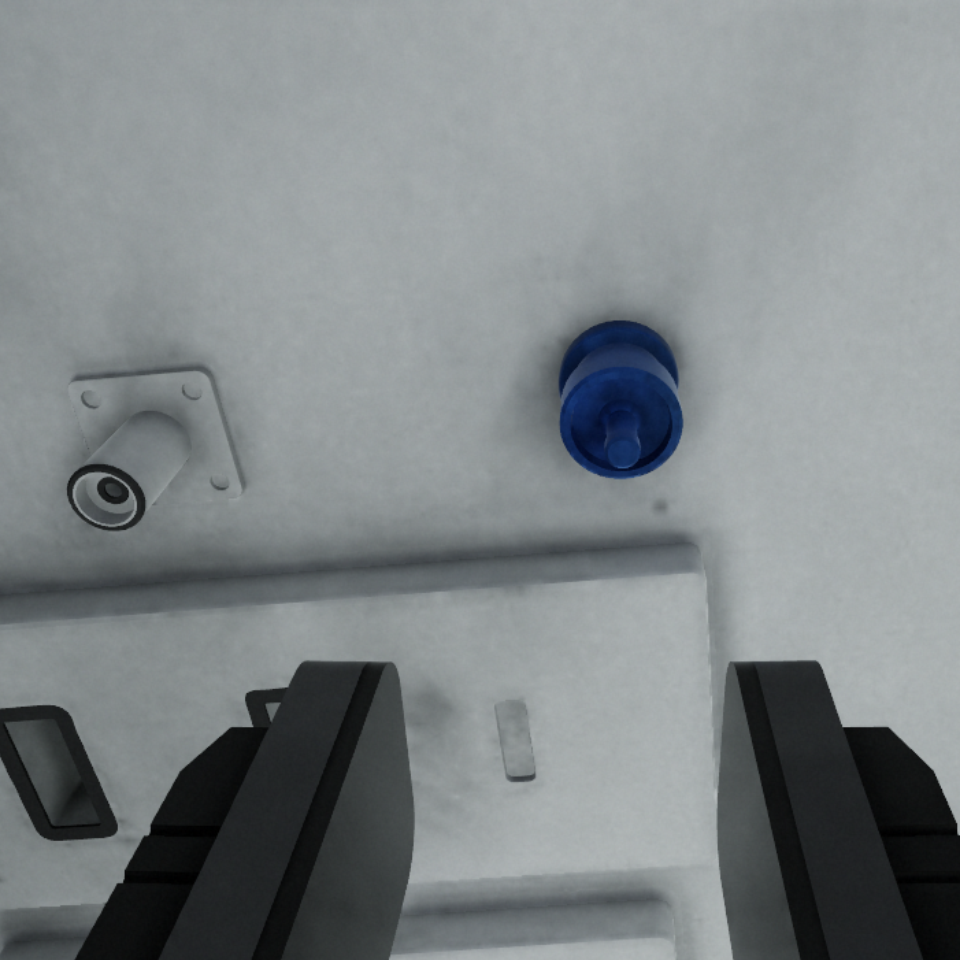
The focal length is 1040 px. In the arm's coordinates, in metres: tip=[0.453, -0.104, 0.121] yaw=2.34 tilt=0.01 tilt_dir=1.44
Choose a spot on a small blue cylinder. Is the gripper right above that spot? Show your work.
Small blue cylinder: pixel (605, 381)
Going straight down, the gripper lands at: (575, 478)
Error right in the image ≈ 0.003 m
Error up in the image ≈ 0.018 m
Image right, in the arm's axes = (cos(yaw), sin(yaw)) = (cos(2.34), sin(2.34)) = (-0.696, 0.718)
Image up, in the arm's axes = (-sin(yaw), cos(yaw)) = (-0.718, -0.696)
Move = error right · image right + error up · image up = 0.003 · (-0.696, 0.718) + 0.018 · (-0.718, -0.696) = (-0.015, -0.010) m
Target = tip + move = (0.453, -0.104) + (-0.015, -0.010) = (0.438, -0.114) m
Distance to move = √((-0.015)² + (-0.010)²) = 0.018 m
Lined up (within 0.02 m)? 0.018 < 0.02, so yes
